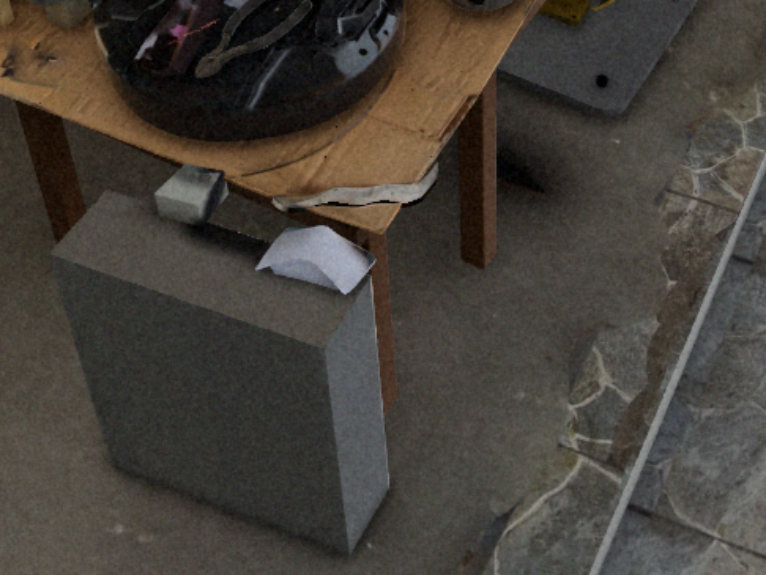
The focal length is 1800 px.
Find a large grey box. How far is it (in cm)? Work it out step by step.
Location: (308, 430)
Edges: (68, 321), (384, 423)
Size in the image = √((384 - 68)² + (423 - 321)²) = 332 px
True size ≈ 35.9 cm
Distance from the camera = focal length · true size / size in the image = 1800 · 35.9 / 332 = 194.6 cm
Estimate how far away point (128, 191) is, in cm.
242.2
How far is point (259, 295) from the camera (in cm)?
179.0
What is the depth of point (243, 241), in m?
1.837
